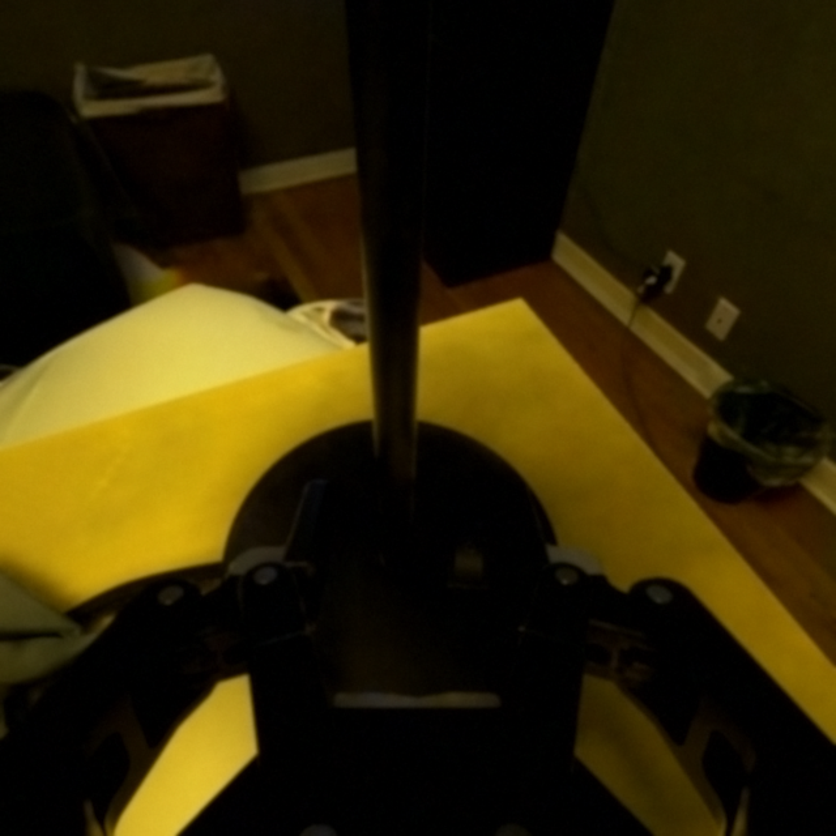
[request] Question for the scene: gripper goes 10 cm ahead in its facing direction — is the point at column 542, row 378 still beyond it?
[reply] Yes
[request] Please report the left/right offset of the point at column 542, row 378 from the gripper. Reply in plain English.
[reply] The side-to-side move that centers the gripper on the point at column 542, row 378 is 7 cm to the right.
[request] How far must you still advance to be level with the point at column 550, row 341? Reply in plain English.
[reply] Counting only the direction the gripper points, the point at column 550, row 341 is ahead of the jaw tips by 15 cm.
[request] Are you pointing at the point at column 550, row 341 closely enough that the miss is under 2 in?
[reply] No
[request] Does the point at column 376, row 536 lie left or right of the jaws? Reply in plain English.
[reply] The point at column 376, row 536 lies to the gripper's left.
